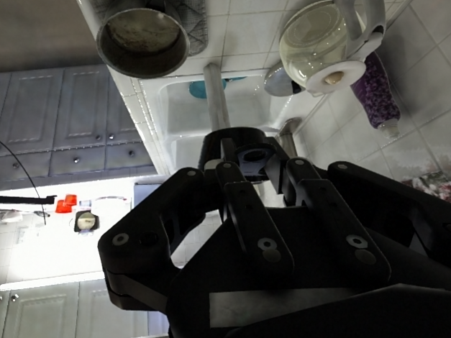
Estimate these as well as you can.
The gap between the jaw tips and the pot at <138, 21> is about 39 cm.
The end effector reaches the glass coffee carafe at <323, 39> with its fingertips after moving 18 cm right, 7 cm up and 30 cm forward.
